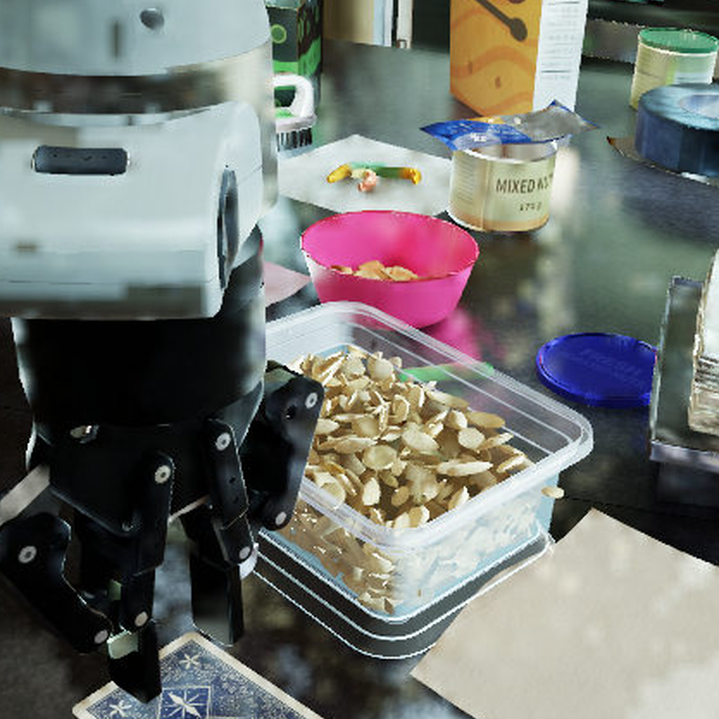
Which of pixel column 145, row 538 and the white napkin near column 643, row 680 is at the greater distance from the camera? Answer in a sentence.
Looking at pixel column 145, row 538 and the white napkin near column 643, row 680, the one further back is the white napkin near column 643, row 680.
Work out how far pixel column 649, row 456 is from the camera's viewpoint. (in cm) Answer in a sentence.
The camera sees pixel column 649, row 456 at a depth of 56.4 cm.
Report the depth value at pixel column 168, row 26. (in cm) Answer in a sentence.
In this image, the depth of pixel column 168, row 26 is roughly 28.4 cm.
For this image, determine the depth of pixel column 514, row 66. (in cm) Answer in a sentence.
The z-distance from the camera to pixel column 514, row 66 is 108.8 cm.
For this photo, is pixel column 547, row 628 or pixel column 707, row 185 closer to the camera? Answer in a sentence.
Of pixel column 547, row 628 and pixel column 707, row 185, the lower depth value goes to pixel column 547, row 628.
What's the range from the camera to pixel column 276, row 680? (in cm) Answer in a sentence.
The picture puts pixel column 276, row 680 at a depth of 46.6 cm.
